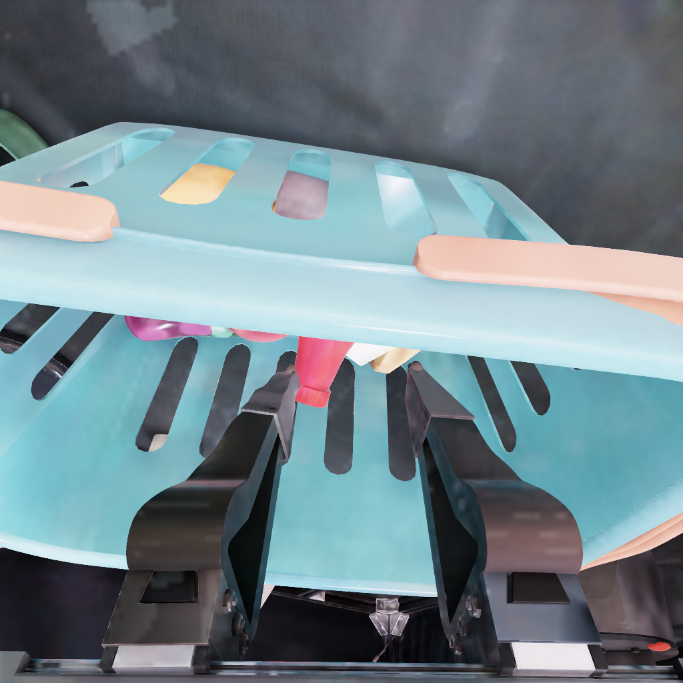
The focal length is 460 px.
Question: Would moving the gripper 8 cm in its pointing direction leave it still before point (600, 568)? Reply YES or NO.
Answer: NO.

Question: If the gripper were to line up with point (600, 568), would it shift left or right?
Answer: Right, no doubt.

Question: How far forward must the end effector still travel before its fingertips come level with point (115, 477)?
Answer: 1.5 cm along the approach axis.

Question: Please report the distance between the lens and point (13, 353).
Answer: It's roughly 18.1 cm from the lens.

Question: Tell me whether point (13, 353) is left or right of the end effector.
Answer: Confirmed: left.

